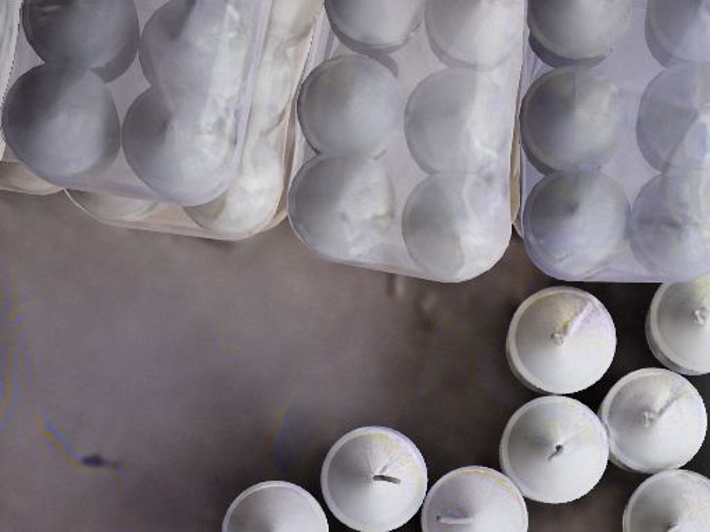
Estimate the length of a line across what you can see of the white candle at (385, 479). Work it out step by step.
Actual size: about 3.8 cm
Endpoints: (320, 479), (426, 479)
Size in the image = 426 - 320 = 106 px
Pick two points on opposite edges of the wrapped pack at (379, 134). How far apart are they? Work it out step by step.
Actual size: about 7.5 cm
Endpoints: (295, 129), (511, 143)
Size in the image = sqrt((511 - 295)^2 + (143 - 129)^2) = 216 px
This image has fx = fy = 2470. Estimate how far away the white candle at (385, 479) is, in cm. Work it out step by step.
Depth = focal length * actual size / size in the image = 2470 * 3.8 / 106 = 88.5 cm
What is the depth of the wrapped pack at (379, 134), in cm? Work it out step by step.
Depth = focal length * actual size / size in the image = 2470 * 7.5 / 216 = 85.8 cm
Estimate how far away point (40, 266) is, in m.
0.928
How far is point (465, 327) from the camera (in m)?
0.925
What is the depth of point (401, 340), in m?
0.925
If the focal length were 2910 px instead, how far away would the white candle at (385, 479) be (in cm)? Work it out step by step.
Depth = focal length * actual size / size in the image = 2910 * 3.8 / 106 = 104.3 cm
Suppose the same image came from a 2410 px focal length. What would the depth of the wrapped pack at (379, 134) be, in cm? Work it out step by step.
Depth = focal length * actual size / size in the image = 2410 * 7.5 / 216 = 83.7 cm
